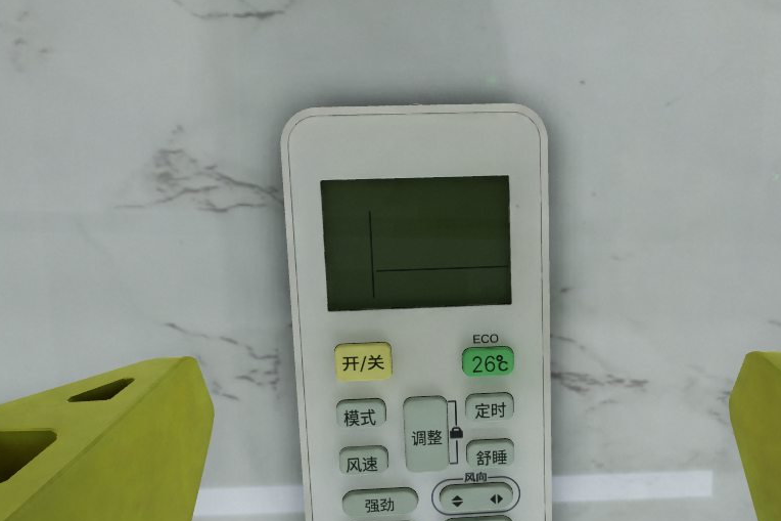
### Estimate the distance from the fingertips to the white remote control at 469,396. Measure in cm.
3.7 cm

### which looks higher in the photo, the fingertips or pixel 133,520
the fingertips

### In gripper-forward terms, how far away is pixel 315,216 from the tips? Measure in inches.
1.5 in

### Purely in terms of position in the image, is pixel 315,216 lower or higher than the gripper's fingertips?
higher

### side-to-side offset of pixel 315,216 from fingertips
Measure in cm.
left: 3.2 cm

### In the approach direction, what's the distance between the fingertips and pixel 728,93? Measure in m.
0.070 m

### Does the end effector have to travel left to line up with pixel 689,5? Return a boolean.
false

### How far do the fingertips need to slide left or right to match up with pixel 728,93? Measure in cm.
right: 6.0 cm

